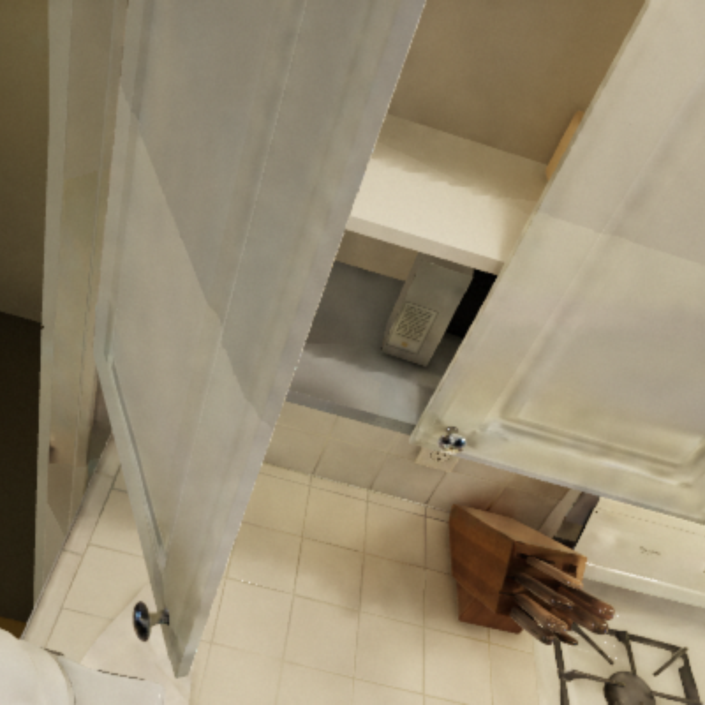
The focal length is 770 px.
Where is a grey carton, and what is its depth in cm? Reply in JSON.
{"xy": [436, 282], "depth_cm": 89.1}
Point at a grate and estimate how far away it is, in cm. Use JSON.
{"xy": [675, 654], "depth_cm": 133.6}
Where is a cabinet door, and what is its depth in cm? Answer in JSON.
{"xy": [221, 228], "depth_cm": 43.4}
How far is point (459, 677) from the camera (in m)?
1.20
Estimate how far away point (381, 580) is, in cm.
129.1
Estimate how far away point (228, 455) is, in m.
0.45
